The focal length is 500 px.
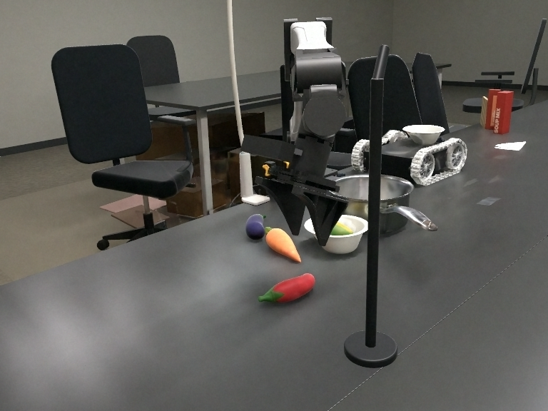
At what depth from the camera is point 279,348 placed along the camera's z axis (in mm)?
684

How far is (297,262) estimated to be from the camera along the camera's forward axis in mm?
930

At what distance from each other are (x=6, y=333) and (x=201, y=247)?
378 mm

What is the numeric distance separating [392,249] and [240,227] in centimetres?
33.1

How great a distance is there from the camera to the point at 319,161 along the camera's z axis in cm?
75.0

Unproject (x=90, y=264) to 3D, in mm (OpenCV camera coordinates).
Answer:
(-348, 112, 960)

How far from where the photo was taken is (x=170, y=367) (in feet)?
2.150

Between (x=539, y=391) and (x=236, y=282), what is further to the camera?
(x=236, y=282)

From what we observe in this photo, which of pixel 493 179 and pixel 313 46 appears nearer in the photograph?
pixel 313 46

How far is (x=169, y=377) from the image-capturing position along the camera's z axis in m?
0.637

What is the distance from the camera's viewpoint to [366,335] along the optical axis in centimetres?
65.6

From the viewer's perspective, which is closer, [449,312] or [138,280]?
[449,312]

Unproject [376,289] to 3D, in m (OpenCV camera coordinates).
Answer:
(0.128, 0.105, 0.630)

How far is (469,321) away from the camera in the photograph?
0.726m

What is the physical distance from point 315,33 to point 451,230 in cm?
48.6

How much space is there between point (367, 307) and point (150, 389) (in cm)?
28.8

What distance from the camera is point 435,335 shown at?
0.698 metres
